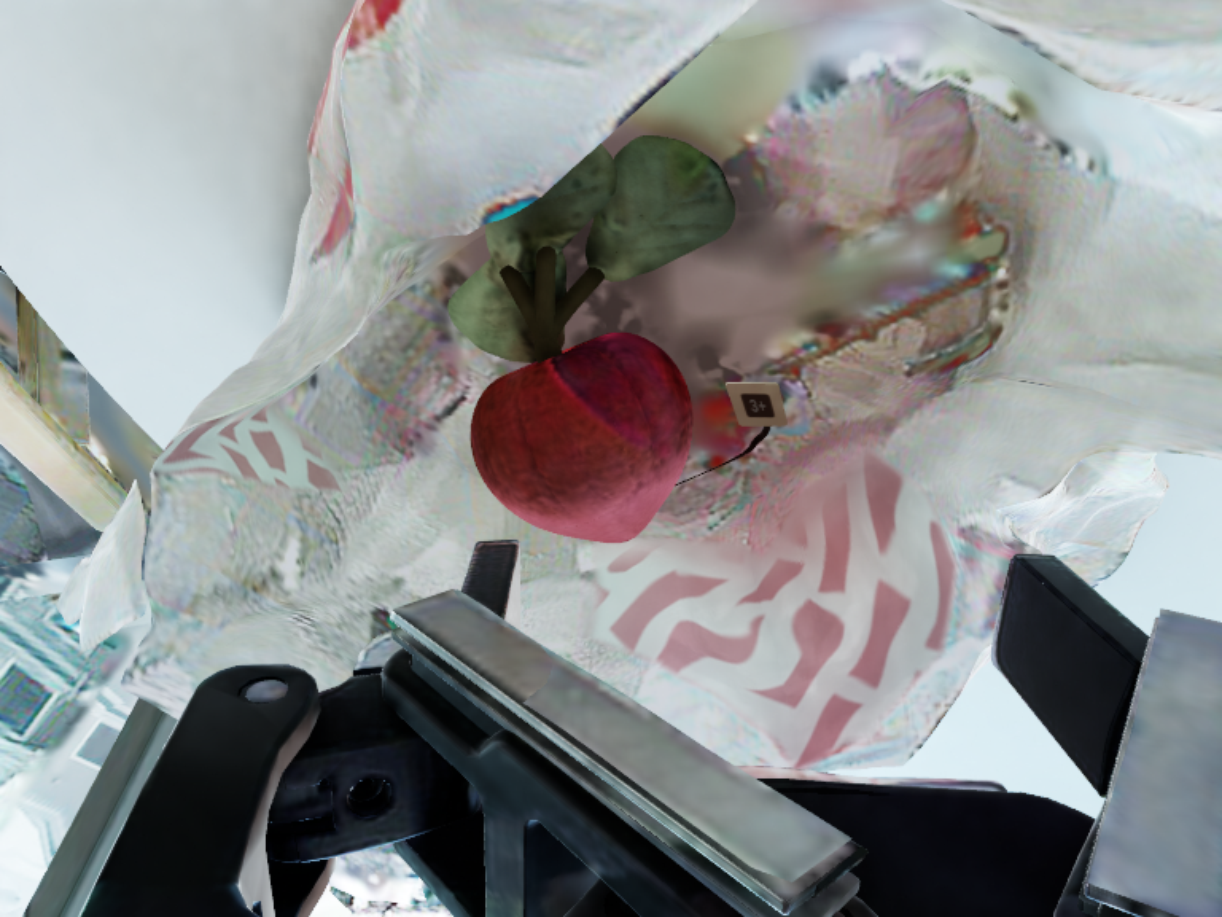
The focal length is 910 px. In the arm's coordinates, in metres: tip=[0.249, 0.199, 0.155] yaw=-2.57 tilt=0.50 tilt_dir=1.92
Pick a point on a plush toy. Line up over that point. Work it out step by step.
Plush toy: pixel (592, 476)
Going straight down, the gripper lands at: (764, 135)
Gap right in the image ≈ -0.040 m
Gap up in the image ≈ -0.077 m
Image right, in the arm's axes = (cos(yaw), sin(yaw)) = (cos(-2.57), sin(-2.57)) = (-0.841, -0.541)
Image up, in the arm's axes = (-sin(yaw), cos(yaw)) = (0.541, -0.841)
Move = gap right * image right + gap up * image up = -0.040 * (-0.841, -0.541) + (-0.077) * (0.541, -0.841) = (-0.008, 0.086) m
New position = tip + move = (0.249, 0.199) + (-0.008, 0.086) = (0.241, 0.285) m
Distance to move = sqrt((-0.008)^2 + 0.086^2) = 0.086 m
Lined up before the move (within 0.02 m)? 0.086 >= 0.02, so no
